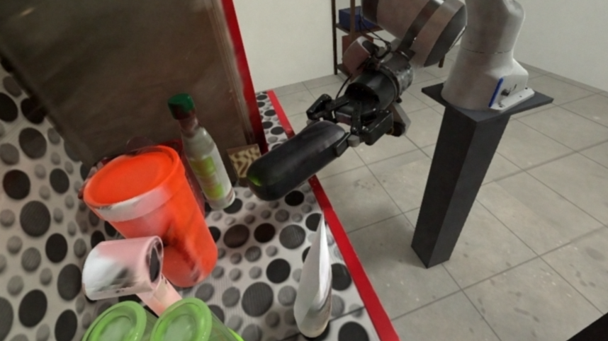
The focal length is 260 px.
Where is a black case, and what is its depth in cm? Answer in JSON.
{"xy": [288, 168], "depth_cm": 34.6}
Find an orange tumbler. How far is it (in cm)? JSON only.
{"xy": [150, 175], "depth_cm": 30.2}
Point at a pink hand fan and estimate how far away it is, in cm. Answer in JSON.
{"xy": [130, 272], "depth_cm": 25.2}
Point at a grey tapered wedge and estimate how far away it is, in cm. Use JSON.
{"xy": [316, 296], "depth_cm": 22.0}
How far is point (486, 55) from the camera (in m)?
0.598
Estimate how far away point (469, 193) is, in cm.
89.3
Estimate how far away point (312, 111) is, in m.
0.455
